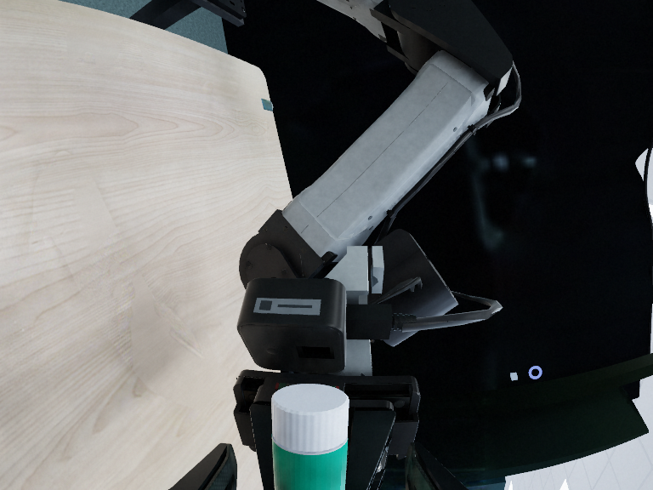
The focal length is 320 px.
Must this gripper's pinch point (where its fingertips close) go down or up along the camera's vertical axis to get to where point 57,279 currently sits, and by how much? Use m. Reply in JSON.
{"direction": "up", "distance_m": 0.055}

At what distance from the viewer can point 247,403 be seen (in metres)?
0.164

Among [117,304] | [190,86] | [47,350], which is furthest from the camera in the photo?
[190,86]

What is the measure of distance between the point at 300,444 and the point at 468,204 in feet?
4.632

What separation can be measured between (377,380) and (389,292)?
0.196 feet

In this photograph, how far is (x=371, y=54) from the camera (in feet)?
4.221

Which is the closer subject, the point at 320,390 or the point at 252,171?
the point at 320,390

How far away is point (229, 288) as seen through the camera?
1.196 feet

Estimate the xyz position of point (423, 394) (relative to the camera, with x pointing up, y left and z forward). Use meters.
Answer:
(-0.741, -0.479, 1.416)

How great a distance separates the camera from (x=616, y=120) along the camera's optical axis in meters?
1.016

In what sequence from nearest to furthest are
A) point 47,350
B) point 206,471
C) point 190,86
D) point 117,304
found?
1. point 206,471
2. point 47,350
3. point 117,304
4. point 190,86

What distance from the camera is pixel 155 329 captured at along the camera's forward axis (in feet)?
0.819

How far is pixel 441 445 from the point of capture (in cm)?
115.7

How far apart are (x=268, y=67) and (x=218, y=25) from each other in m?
0.427

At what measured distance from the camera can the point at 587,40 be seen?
0.938 meters

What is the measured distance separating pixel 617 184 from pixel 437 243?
99.0 cm

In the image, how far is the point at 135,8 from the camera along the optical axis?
855 mm

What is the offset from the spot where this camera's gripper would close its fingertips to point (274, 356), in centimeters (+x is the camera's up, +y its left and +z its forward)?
(3.2, 2.1, 3.1)

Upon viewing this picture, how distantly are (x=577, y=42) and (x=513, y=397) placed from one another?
1686mm

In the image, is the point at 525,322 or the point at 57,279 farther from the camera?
the point at 525,322

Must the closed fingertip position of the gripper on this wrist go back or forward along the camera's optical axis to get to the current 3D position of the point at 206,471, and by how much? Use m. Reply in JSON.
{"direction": "back", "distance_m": 0.022}

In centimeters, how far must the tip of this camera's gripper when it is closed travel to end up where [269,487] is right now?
3.5

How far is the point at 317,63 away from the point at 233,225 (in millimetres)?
1298

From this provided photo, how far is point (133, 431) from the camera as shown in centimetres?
19.8

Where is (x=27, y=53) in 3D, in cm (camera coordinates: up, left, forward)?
(14.6, 22.7, 13.3)

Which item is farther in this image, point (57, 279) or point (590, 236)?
point (590, 236)

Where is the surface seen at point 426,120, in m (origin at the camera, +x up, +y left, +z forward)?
(0.089, -0.072, 0.209)
